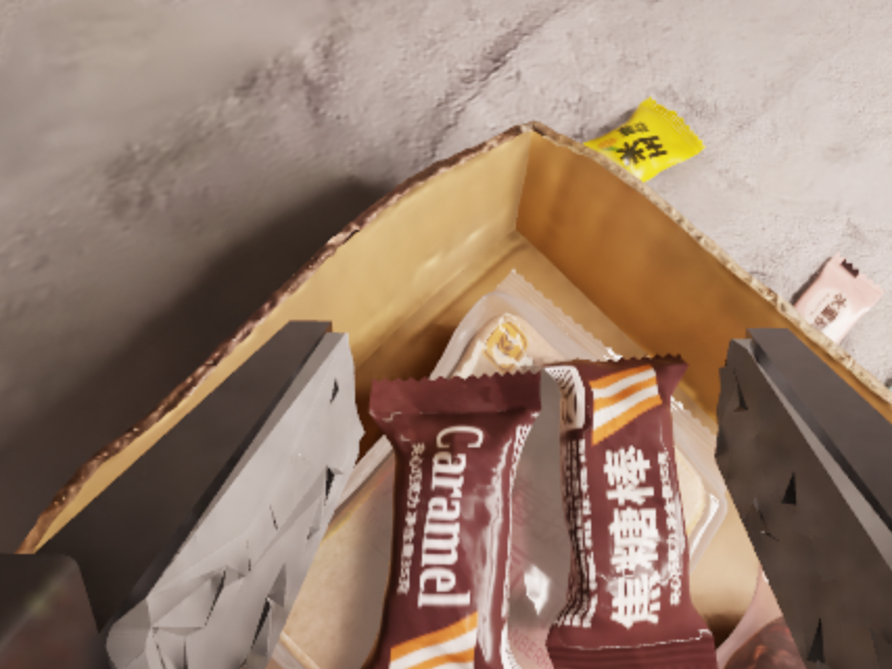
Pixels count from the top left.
1. If you want to line up with the brown chocolate bar at [433, 640], is it a left or a right move?
left
2. Work out where to send the fingers, relative to themselves, to reach the surface at [847, 49].
right by 0.135 meters, up by 0.035 meters, forward by 0.244 meters
3. Which way is the surface at [567, 260], left or right of the gripper jaws?
right
